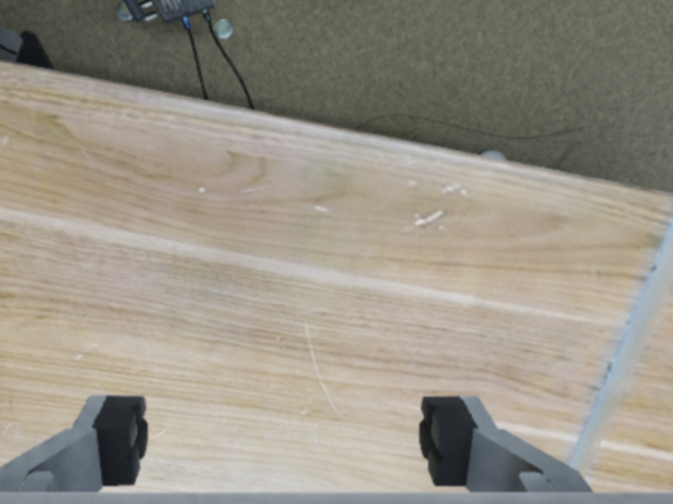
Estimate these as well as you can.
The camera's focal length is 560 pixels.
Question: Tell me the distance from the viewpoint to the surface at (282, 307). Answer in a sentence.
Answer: It's roughly 45.1 centimeters from the lens.

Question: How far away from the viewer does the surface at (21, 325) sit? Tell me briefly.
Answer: Somewhere near 43.4 centimeters.

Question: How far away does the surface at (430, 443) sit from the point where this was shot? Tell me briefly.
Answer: 15.6 centimeters.

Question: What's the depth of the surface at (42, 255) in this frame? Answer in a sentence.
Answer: I'd say 41.9 centimeters.

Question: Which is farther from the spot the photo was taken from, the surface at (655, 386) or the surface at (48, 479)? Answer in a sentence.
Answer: My answer is the surface at (655, 386).

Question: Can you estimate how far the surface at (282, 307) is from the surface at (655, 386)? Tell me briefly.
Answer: About 32.2 centimeters, straight-line.

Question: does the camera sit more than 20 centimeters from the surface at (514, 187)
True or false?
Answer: true

